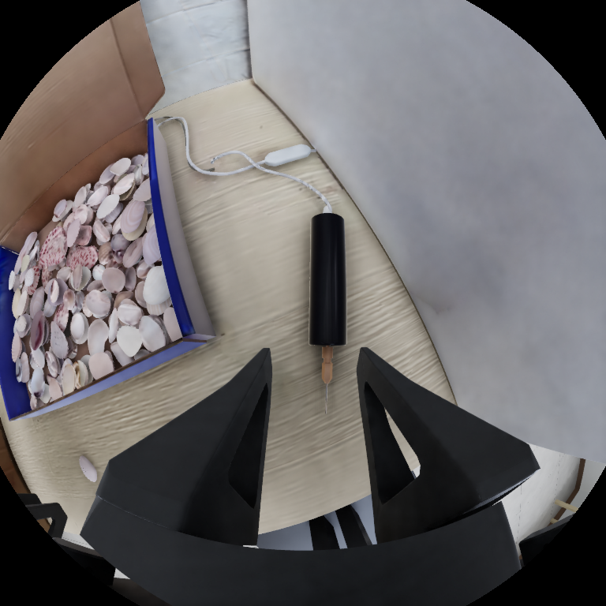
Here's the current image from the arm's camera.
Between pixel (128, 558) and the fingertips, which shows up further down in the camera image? Pixel (128, 558) is further down in the camera image.
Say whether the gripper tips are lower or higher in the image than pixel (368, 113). In the image, the gripper tips appear lower than pixel (368, 113).
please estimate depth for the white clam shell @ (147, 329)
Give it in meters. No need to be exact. 0.14 m from the camera.
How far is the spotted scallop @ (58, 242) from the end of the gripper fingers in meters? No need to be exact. About 0.26 m.
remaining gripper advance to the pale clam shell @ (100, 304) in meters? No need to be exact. 0.04 m along the approach axis.
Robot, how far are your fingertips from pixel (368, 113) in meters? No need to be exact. 0.14 m in a straight line.
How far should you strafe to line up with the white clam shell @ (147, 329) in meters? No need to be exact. Maybe 0.11 m left.
